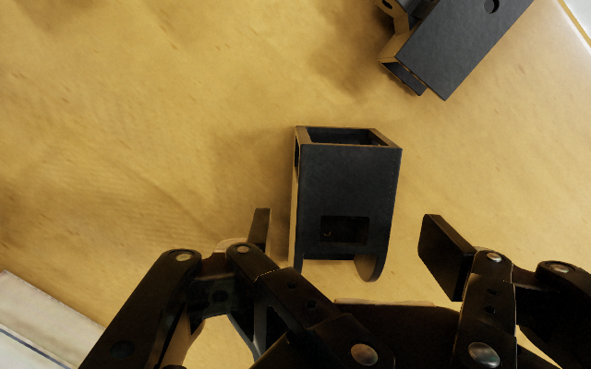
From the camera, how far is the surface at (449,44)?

5.7 in.

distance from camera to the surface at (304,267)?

8.5 in.

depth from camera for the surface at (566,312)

4.2 in.

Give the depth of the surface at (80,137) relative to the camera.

7.3 in.

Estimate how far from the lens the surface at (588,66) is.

7.3 in.

